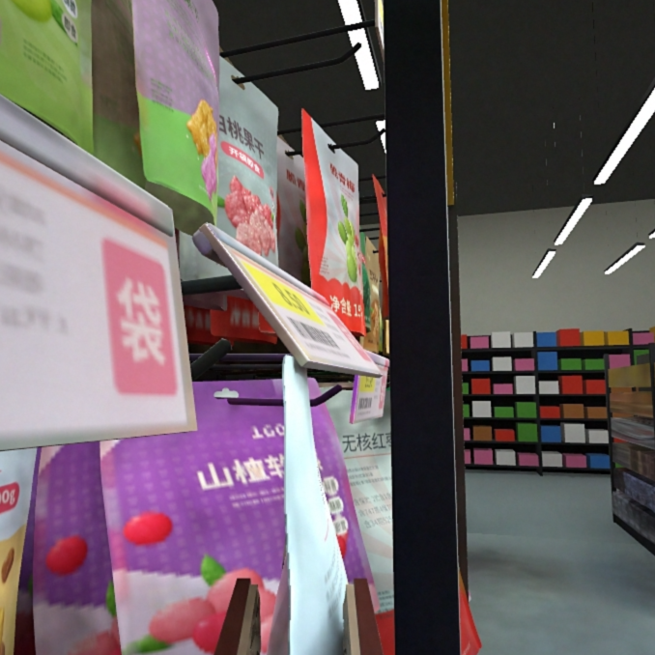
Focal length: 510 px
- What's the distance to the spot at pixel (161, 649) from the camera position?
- 10.7 inches.
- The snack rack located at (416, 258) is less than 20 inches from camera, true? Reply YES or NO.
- YES.
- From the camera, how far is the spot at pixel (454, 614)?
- 9.3 inches.
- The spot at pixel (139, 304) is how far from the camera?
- 3.3 inches.
